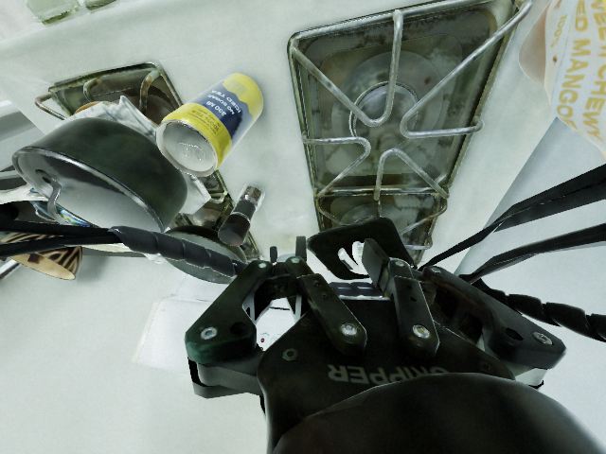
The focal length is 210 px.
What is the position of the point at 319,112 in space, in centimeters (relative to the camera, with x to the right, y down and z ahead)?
(2.4, -16.6, 30.6)

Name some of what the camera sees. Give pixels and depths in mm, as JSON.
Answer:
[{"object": "grate", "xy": [521, 8], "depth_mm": 173}, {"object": "black pot", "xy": [104, 137], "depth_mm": 244}, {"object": "spice mill", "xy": [231, 225], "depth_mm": 317}, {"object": "can", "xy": [222, 108], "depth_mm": 201}, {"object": "cookware", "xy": [104, 202], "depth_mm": 257}]

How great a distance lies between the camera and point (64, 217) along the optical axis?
86.3 cm

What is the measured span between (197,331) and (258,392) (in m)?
0.029

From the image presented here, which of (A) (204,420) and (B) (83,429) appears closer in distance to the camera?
(A) (204,420)

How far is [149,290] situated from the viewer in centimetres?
95.1

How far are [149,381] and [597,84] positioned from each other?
1.060 metres

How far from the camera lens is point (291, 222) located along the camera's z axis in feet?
1.498

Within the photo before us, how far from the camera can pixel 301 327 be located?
0.275ft

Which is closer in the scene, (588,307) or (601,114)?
(601,114)

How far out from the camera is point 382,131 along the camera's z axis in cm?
28.6

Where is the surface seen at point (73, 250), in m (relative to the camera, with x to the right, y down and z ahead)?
(-1.037, 0.105, 0.954)

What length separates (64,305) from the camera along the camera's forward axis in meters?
0.985

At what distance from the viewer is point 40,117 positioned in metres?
0.354

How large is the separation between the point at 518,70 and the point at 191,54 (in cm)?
37.1

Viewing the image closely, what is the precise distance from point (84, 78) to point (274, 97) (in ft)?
0.903

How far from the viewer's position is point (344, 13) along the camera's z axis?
0.704 ft

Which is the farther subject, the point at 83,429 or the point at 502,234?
the point at 83,429
